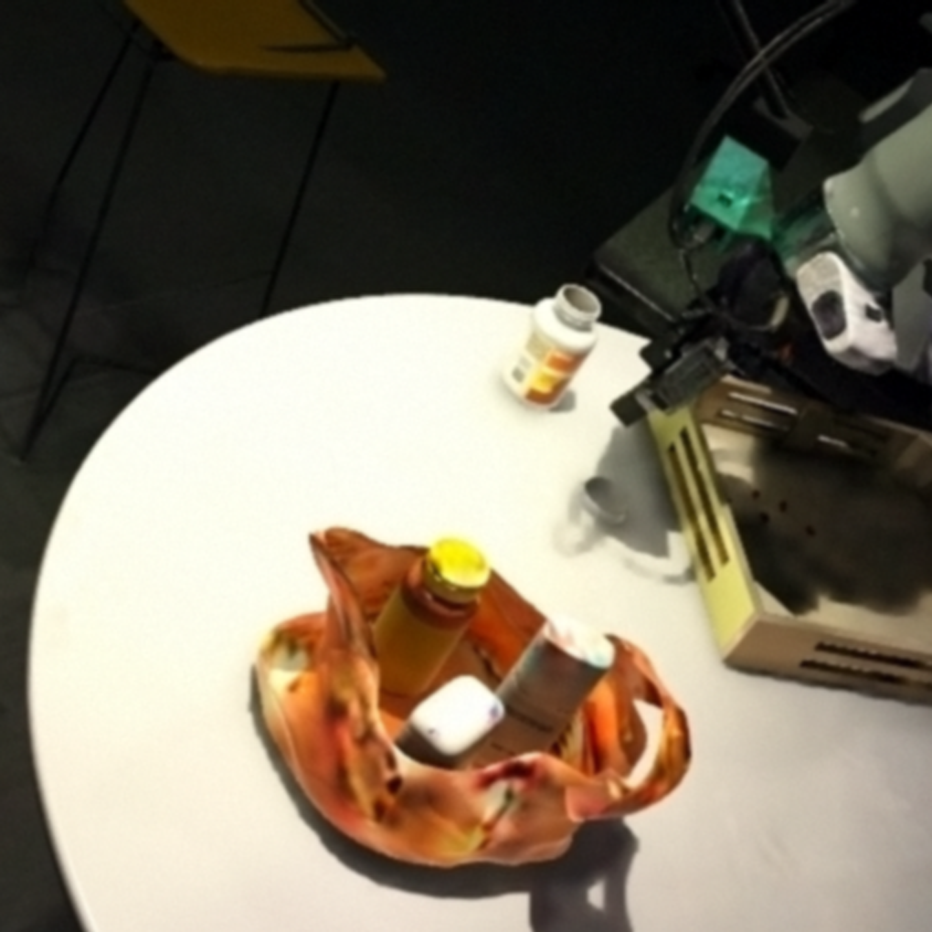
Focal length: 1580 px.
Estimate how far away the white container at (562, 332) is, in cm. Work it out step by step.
Physical size ≈ 10.4 cm
Edge pixels: (519, 401), (587, 289)
Size in pixels = sqrt((587 - 519)^2 + (401 - 289)^2) = 131 px
Distance = focal length * physical size / size in pixels = 1580 * 10.4 / 131 = 125.4 cm
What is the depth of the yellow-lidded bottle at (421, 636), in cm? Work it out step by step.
Physical size ≈ 4.8 cm
Edge pixels: (382, 612), (449, 653)
Size in pixels = sqrt((449 - 382)^2 + (653 - 612)^2) = 79 px
Distance = focal length * physical size / size in pixels = 1580 * 4.8 / 79 = 96.0 cm
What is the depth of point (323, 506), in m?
1.08
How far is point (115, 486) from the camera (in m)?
1.00
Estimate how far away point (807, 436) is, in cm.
139.3
